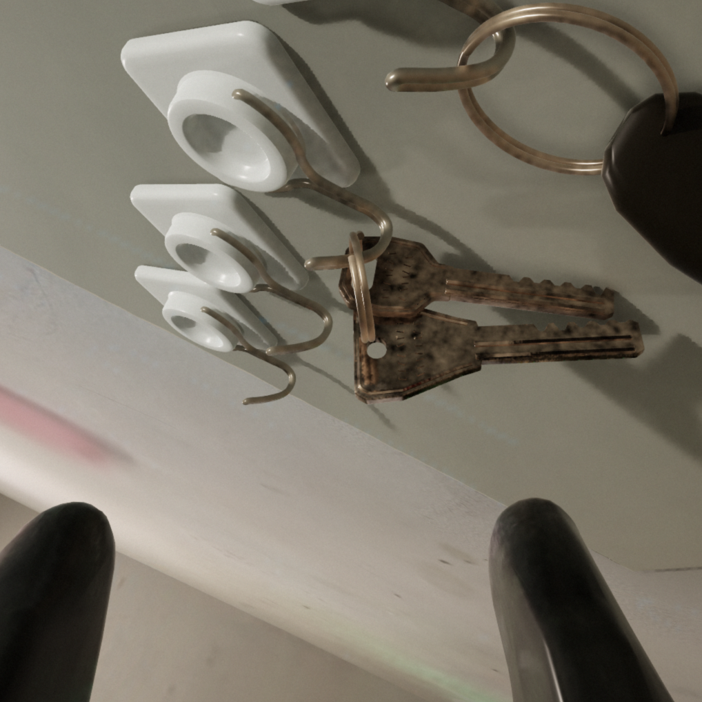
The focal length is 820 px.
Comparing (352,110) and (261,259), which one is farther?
(261,259)

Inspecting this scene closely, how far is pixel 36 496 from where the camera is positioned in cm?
169.8

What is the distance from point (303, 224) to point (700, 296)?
0.09 m

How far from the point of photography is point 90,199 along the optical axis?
0.25 meters

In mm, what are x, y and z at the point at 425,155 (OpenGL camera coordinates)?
(15, 38, -159)

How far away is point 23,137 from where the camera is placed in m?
0.23

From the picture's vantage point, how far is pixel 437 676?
1368mm

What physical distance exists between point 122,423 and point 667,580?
38.8cm

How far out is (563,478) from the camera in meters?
0.29

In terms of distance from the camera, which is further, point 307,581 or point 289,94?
point 307,581

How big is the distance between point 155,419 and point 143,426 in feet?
0.14

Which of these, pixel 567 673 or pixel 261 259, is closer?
pixel 567 673

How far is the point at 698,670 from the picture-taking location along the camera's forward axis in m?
0.47

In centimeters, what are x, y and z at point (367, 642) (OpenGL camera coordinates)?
(2.7, -49.3, -138.7)

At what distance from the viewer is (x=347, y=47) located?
0.14 metres

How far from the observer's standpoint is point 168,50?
0.16m

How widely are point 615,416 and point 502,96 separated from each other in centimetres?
11.7
